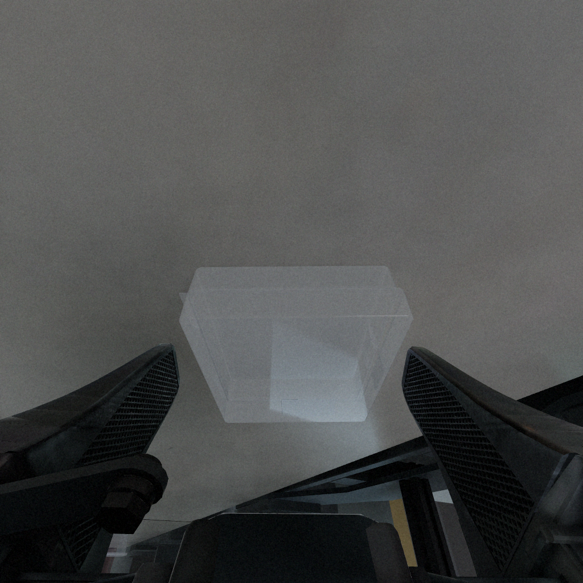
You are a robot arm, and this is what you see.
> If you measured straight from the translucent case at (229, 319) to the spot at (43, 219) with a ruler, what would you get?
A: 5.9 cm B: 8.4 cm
B
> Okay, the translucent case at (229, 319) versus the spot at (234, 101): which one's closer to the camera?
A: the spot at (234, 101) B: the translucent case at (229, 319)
A
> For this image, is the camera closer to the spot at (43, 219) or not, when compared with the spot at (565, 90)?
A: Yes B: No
B
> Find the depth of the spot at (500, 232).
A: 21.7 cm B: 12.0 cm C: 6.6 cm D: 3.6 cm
B
